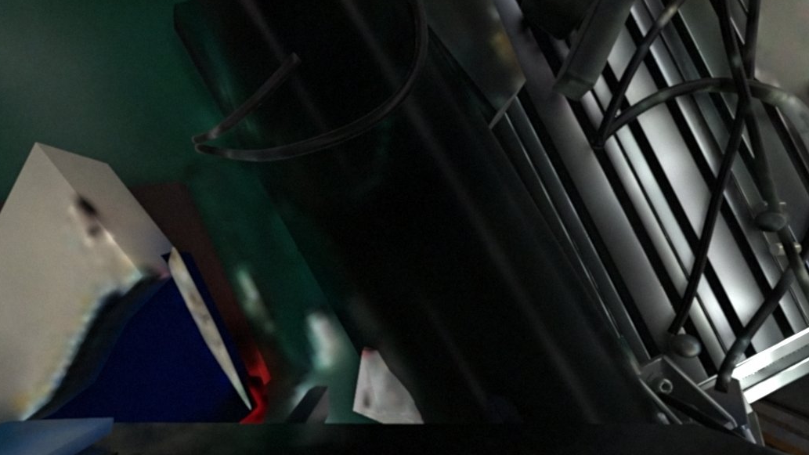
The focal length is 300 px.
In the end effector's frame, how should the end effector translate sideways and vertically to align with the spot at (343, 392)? Left: 0.045 meters, then down: 0.017 meters
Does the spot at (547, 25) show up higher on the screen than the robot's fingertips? Yes
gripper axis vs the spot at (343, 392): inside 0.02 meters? No
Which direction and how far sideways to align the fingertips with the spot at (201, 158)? Left: 0.143 meters
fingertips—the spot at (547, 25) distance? Approx. 0.253 meters
